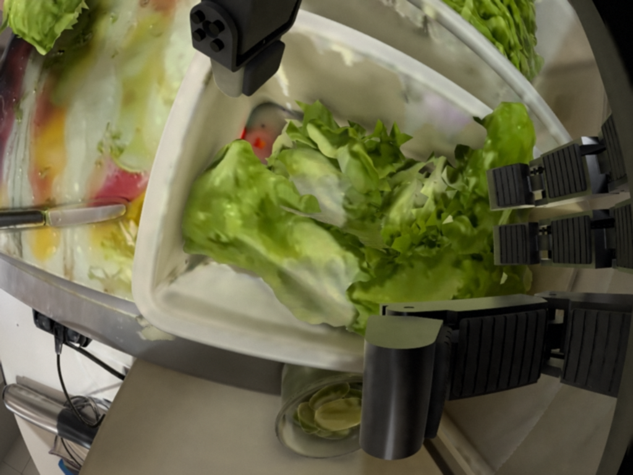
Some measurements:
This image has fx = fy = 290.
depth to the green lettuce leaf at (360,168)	15.7 cm
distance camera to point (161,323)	13.0 cm
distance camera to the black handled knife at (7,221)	17.0 cm
